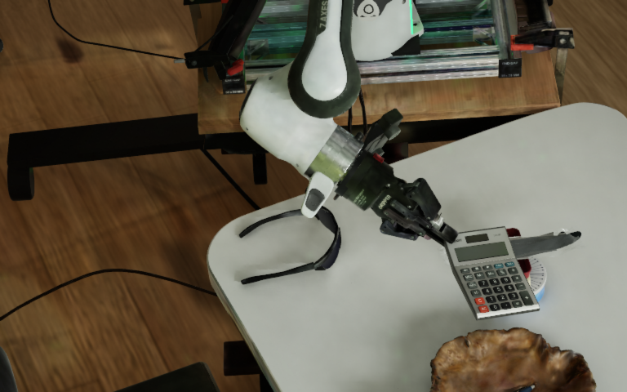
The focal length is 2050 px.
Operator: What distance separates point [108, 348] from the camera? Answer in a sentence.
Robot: It's roughly 4.07 m from the lens.
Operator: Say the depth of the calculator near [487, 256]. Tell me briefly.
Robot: Approximately 2.92 m.
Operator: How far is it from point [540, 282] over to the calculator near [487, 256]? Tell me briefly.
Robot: Roughly 0.20 m in a straight line.
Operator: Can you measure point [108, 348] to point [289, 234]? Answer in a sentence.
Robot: My estimate is 0.93 m.
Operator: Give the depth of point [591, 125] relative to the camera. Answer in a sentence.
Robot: Its depth is about 3.39 m.
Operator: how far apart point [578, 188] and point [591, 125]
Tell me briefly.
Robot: Roughly 0.16 m.
